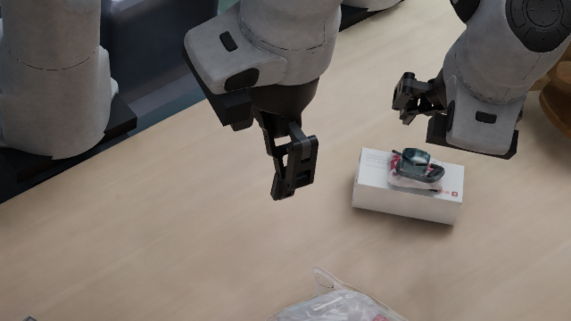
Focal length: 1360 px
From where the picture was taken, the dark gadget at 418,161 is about 1.61 m away.
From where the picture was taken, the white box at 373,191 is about 1.63 m away.
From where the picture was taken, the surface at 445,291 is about 1.60 m away.
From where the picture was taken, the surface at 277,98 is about 1.21 m away.
